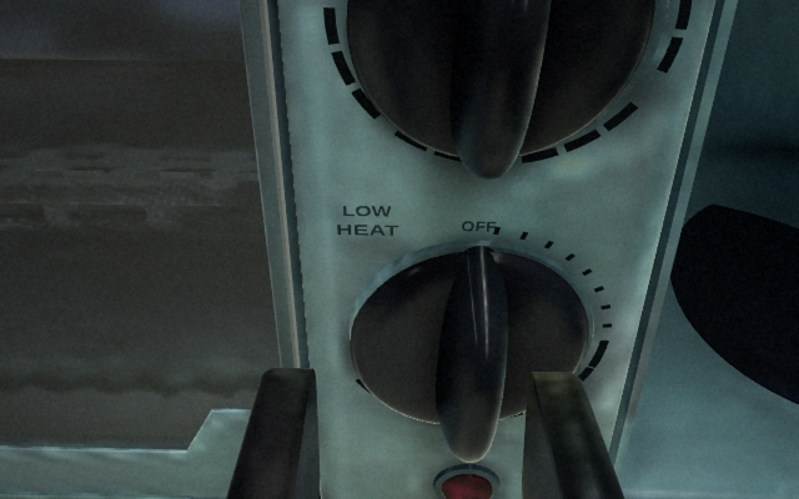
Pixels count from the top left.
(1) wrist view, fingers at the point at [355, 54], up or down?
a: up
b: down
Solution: a
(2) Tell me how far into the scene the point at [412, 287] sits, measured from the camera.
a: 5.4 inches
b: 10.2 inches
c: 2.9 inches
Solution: a
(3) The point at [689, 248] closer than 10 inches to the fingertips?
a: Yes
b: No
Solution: a
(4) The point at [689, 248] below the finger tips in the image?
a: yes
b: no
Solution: b
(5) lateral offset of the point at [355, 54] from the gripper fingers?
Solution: Left by 0.3 inches
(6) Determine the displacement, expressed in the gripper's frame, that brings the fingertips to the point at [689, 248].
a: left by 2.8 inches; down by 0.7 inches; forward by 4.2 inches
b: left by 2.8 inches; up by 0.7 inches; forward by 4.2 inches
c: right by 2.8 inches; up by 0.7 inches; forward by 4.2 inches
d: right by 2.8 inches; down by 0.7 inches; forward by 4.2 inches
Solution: d
